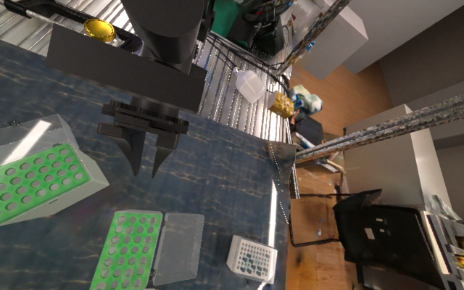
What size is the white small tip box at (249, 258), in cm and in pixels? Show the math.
Real span ≈ 14.0 cm
Edges: (228, 253), (276, 265)
Span in pixels = √((276 - 228)² + (265 - 253)²) = 49 px
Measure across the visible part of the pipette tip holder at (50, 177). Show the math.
Real span ≈ 20.4 cm
Edges: (36, 118), (56, 213)
Span in pixels = √((56 - 36)² + (213 - 118)²) = 97 px
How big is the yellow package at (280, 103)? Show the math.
Real span ≈ 13.6 cm
Edges: (268, 97), (293, 111)
Span in pixels = √((293 - 268)² + (111 - 97)²) = 29 px
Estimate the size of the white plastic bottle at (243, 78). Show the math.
Real span ≈ 17.2 cm
Edges: (234, 68), (260, 97)
Span in pixels = √((260 - 234)² + (97 - 68)²) = 39 px
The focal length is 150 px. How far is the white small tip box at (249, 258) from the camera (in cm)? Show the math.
Distance = focal length · real span / span in pixels = 150 · 14.0 / 49 = 42.9 cm
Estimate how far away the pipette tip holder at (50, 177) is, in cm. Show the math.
Distance = focal length · real span / span in pixels = 150 · 20.4 / 97 = 31.5 cm
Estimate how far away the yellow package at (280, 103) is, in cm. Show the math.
Distance = focal length · real span / span in pixels = 150 · 13.6 / 29 = 70.3 cm
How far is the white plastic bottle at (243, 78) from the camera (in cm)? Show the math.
Distance = focal length · real span / span in pixels = 150 · 17.2 / 39 = 66.2 cm
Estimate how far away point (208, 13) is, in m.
0.185
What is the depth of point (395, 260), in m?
1.006
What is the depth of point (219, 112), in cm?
61.1
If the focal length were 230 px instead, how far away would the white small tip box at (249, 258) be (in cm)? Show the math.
Distance = focal length · real span / span in pixels = 230 · 14.0 / 49 = 65.7 cm
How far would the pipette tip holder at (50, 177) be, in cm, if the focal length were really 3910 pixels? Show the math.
Distance = focal length · real span / span in pixels = 3910 · 20.4 / 97 = 822.3 cm
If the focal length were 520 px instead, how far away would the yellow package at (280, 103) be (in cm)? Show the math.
Distance = focal length · real span / span in pixels = 520 · 13.6 / 29 = 243.9 cm
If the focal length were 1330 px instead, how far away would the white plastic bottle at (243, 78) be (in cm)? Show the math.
Distance = focal length · real span / span in pixels = 1330 · 17.2 / 39 = 586.6 cm
